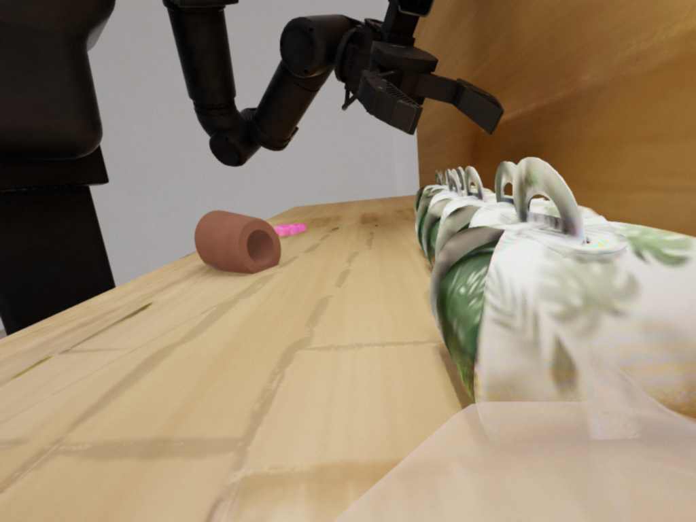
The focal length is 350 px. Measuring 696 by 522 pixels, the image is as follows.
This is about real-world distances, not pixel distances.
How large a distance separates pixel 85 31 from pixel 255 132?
0.27 m

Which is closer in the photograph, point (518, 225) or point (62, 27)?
point (518, 225)

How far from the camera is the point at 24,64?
0.37 metres

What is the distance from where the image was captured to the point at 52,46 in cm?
38.2

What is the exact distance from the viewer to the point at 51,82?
387 millimetres

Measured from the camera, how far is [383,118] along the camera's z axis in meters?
0.35

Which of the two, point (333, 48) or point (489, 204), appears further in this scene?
point (333, 48)

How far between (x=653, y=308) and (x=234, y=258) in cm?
30.8

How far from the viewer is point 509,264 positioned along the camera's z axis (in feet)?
0.31

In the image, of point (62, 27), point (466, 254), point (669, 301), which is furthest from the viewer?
point (62, 27)

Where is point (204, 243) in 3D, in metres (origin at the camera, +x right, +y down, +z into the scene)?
(-0.144, -0.017, 0.349)

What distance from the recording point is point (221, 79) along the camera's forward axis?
600mm

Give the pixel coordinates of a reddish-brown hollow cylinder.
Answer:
(237, 249)

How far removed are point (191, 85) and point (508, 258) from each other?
66.9 cm

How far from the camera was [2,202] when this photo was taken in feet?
1.64

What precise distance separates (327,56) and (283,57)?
6.7 cm

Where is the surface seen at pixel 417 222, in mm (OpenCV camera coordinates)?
(73, -40, 361)

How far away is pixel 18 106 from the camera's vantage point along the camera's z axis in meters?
0.37
